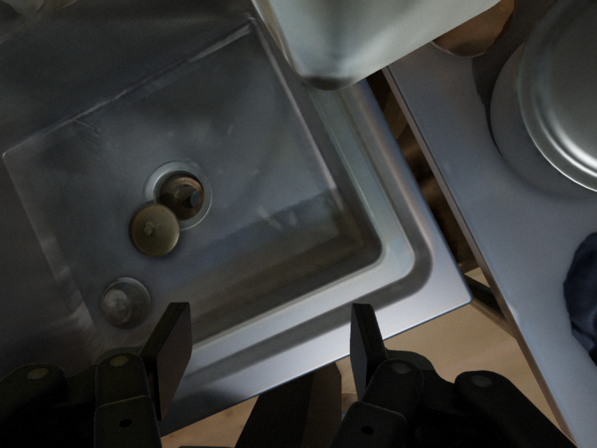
Is distance camera to the tarnished drain plug at (158, 240) smaller than 50 in?
Answer:
Yes
Is distance camera to pixel (467, 381) smaller than 2.3 in?
Answer:
No
Is distance camera to the metal pot at (510, 145) smaller than 7 in?
Answer:
No
Is distance camera to pixel (361, 120) smaller than 30 in?
Answer:
Yes
